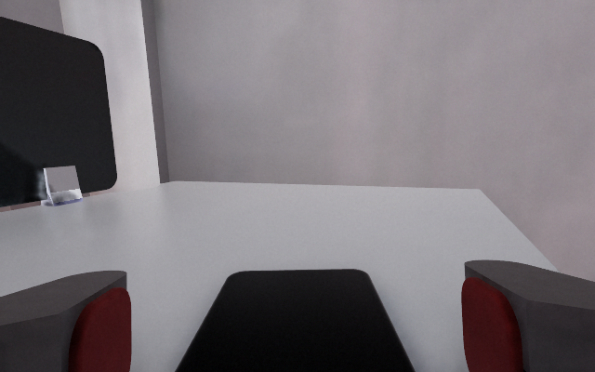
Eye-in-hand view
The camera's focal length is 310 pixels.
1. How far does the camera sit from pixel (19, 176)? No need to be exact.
Roughly 17 in
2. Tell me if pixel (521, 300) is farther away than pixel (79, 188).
Nope
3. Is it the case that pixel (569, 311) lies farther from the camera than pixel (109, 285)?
Nope
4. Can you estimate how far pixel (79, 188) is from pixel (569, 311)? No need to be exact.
Roughly 23 in
